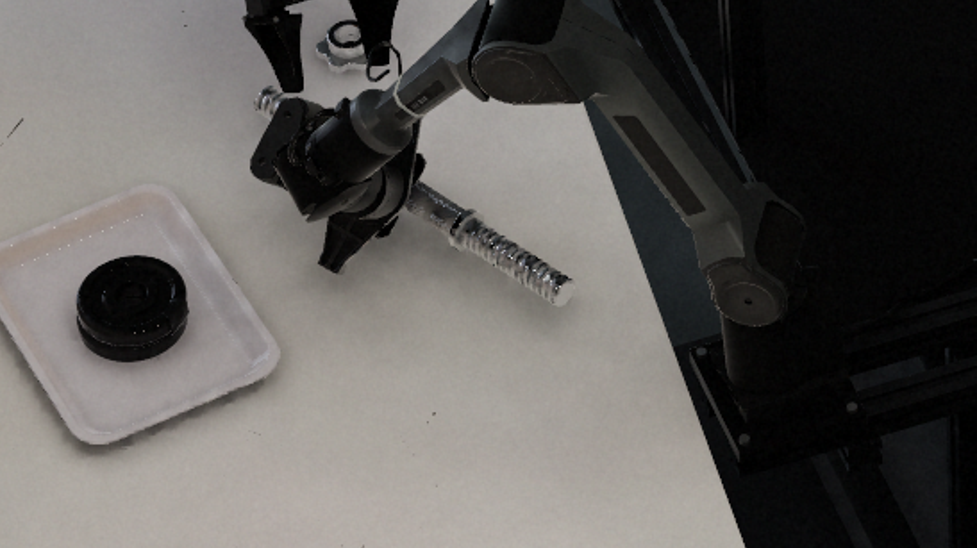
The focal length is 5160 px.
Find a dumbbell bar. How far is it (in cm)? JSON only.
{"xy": [506, 254], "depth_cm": 436.4}
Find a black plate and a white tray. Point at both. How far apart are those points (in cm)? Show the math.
Black plate: at (93, 309), depth: about 439.6 cm
White tray: at (111, 395), depth: about 437.0 cm
Offset across the image: about 7.4 cm
Depth offset = 439.6 - 437.0 = 2.6 cm
Distance = sqrt(offset across the image^2 + depth offset^2) = sqrt(7.4^2 + 2.6^2) = 7.8 cm
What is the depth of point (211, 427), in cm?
433.7
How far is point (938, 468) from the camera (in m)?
4.65
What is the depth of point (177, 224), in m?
4.49
